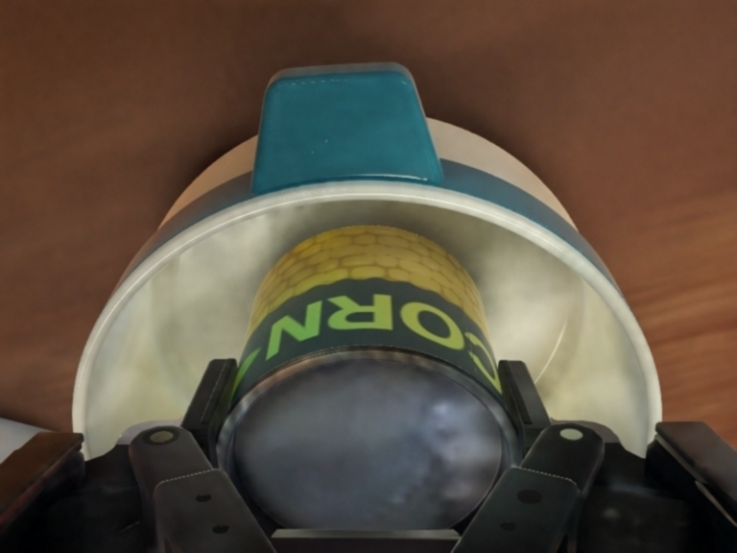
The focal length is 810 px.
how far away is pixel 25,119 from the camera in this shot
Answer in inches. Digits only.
8
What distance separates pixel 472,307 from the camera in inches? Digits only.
8
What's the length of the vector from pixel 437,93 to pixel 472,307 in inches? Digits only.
2
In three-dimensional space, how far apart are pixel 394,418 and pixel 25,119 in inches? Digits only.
5
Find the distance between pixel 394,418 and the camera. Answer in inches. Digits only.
7
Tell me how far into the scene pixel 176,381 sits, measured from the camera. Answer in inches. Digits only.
9
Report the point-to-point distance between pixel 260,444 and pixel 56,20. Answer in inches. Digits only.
4
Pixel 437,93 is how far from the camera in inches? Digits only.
8
